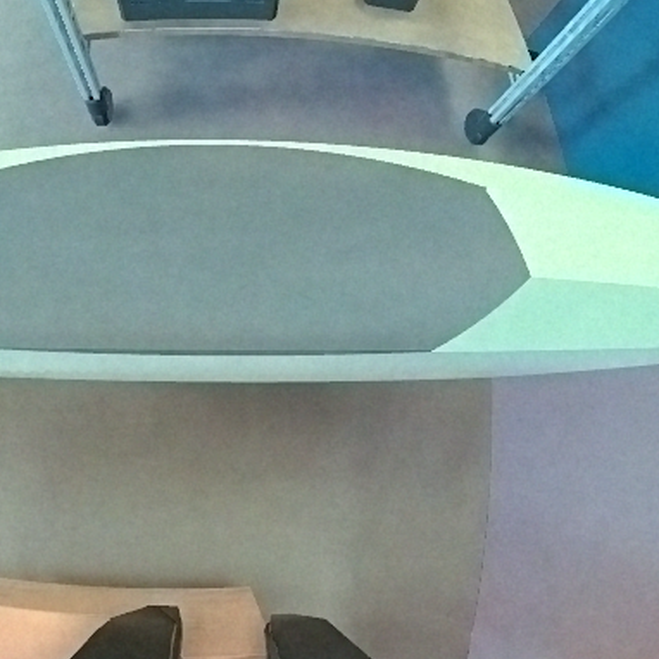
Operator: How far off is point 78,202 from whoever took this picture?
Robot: About 2.1 centimeters.
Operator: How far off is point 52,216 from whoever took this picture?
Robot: About 2.2 centimeters.
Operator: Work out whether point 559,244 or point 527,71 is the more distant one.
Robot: Point 527,71.
